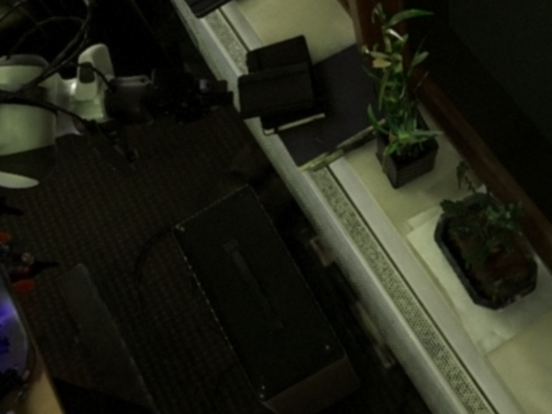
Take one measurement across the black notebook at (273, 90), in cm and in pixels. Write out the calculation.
Real size ≈ 10.7 cm
Edges: (239, 98), (311, 83)
Size in the image = √((311 - 239)² + (98 - 83)²) = 74 px
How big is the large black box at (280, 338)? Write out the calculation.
Real size ≈ 57.6 cm
Edges: (206, 208), (321, 410)
Size in the image = √((321 - 206)² + (410 - 208)²) = 232 px
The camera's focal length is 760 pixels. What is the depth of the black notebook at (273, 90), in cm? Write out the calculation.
Distance = focal length · real size / size in the image = 760 · 10.7 / 74 = 109.9 cm
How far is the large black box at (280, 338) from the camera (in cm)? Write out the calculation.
Distance = focal length · real size / size in the image = 760 · 57.6 / 232 = 188.7 cm
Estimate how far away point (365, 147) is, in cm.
108.6
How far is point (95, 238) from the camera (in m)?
2.246
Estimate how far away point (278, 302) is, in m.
1.644
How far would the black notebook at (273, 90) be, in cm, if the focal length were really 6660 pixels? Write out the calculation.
Distance = focal length · real size / size in the image = 6660 · 10.7 / 74 = 963.0 cm
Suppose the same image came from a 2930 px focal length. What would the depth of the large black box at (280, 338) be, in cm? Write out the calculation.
Distance = focal length · real size / size in the image = 2930 · 57.6 / 232 = 727.4 cm
